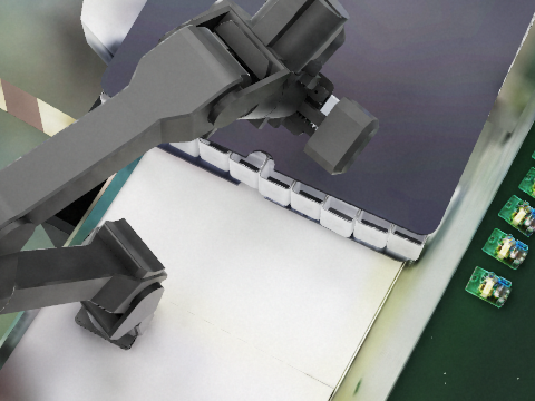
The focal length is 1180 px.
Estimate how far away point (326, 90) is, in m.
1.045
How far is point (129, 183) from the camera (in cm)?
126.4
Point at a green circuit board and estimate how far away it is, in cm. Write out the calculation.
Position in the image: (494, 285)
Opposite edges: (471, 277), (508, 296)
Size in the image = sqrt((508 - 471)^2 + (296 - 277)^2) = 42 px
Physical size ≈ 4.4 cm
Distance = focal length * physical size / size in the image = 1180 * 4.4 / 42 = 123.6 cm
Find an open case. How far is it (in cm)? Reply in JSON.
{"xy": [254, 162], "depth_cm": 126.3}
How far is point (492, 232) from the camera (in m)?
1.289
